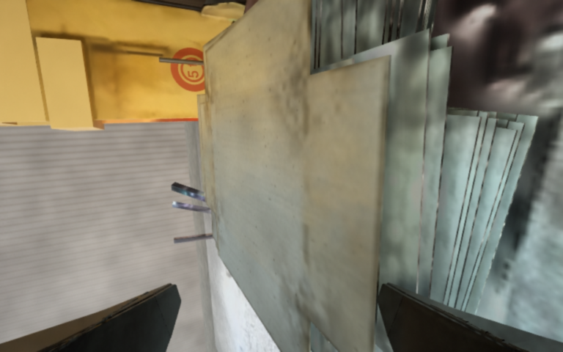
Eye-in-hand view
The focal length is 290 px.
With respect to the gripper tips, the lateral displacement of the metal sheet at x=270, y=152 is 0.2 in to the left.
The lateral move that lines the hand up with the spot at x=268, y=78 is 0.2 in to the left.
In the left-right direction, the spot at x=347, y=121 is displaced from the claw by 1.0 in to the right.
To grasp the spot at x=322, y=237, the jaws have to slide right.
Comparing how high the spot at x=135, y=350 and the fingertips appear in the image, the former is lower.
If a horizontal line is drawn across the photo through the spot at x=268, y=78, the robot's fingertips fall below it.
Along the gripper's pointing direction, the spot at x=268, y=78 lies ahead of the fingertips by 3.6 in.
